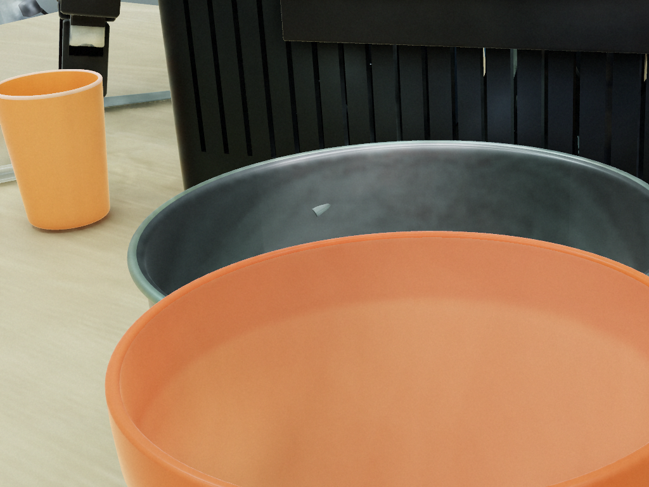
Input: Can you measure the spot at (42, 278) to the small orange cup seen at (42, 158)? Roughly is fine.
Output: Around 5 cm.
Input: Can you measure the spot at (357, 127) to the spot at (579, 316)? Roughly is fine.
Output: Around 23 cm.
Input: From where this photo was taken, how far away is the small orange cup seen at (42, 158)? Roughly is fine.
Output: Around 42 cm.
Input: How far is it from the spot at (196, 427) over to the spot at (22, 461)? Roughly is fine.
Output: Around 13 cm.
Input: Can you see whether the spot at (579, 316) or the spot at (42, 278) is farther from the camera?
Output: The spot at (42, 278).
Input: Relative to the camera, is the spot at (196, 427) nearer than the spot at (615, 173)? (yes/no)
Output: Yes.
Input: How much is the distance from the spot at (157, 267) to the spot at (615, 173)? Roughly is fine.
Output: Around 11 cm.
